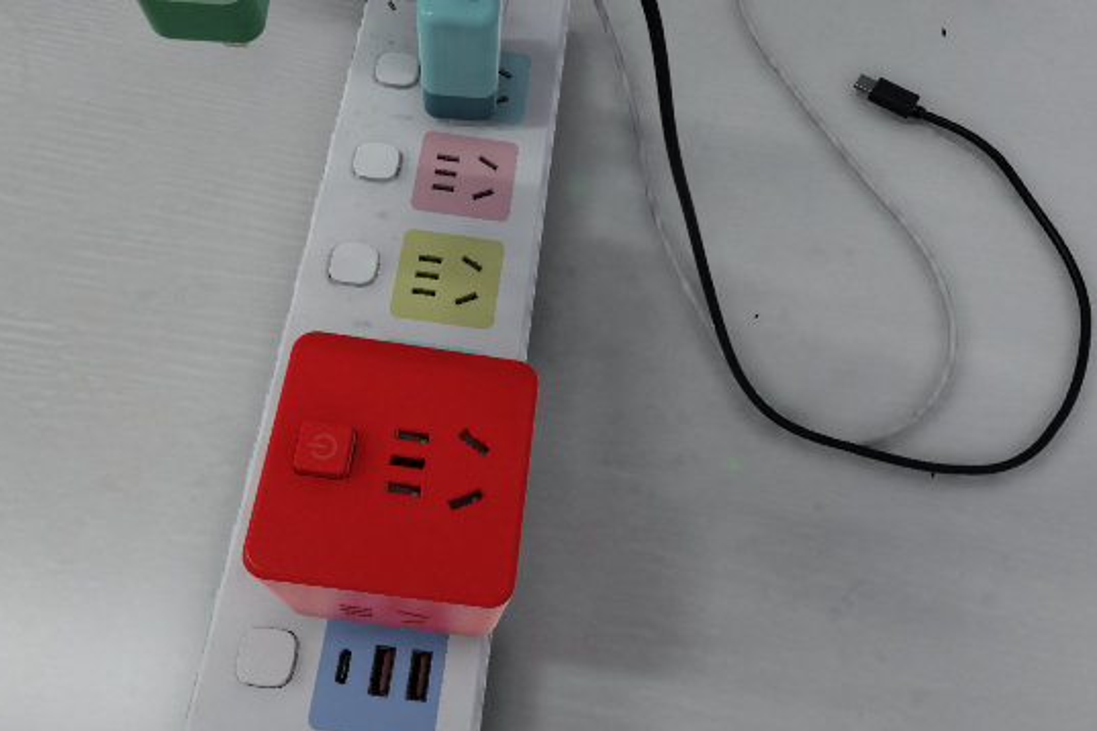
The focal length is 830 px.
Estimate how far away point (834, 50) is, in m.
0.367
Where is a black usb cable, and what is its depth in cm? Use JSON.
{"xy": [891, 94], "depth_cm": 34.9}
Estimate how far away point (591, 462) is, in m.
0.286
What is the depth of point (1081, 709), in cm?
26.8
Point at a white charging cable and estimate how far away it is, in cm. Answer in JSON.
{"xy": [879, 435], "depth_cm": 29.5}
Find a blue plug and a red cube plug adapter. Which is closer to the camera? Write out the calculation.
Blue plug: pixel (450, 90), depth ~ 28.4 cm
Red cube plug adapter: pixel (391, 482), depth ~ 18.8 cm
Comparison: 18.8 < 28.4
Closer: red cube plug adapter
